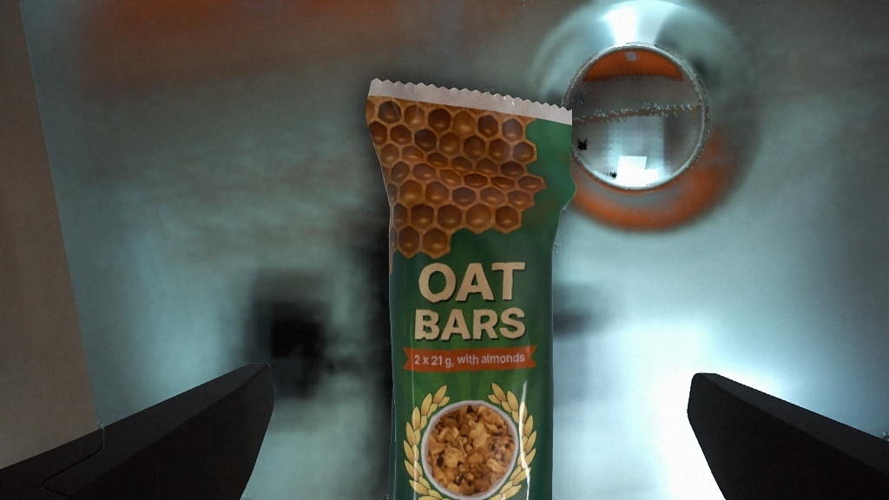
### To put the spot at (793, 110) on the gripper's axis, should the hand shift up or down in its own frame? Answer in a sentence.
It's up in the gripper's frame.

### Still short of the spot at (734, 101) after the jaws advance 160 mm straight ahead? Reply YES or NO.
NO

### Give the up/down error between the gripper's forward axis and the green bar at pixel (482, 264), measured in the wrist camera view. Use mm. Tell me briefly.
22 mm up relative to the gripper axis.

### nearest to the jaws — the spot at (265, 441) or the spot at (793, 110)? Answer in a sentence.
The spot at (265, 441) sits closer.

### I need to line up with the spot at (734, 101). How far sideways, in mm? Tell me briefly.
Approximately 79 mm to the right.

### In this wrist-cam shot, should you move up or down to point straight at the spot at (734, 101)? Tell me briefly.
Up, in the camera frame.

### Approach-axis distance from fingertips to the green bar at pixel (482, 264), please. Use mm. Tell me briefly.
Approximately 21 mm.

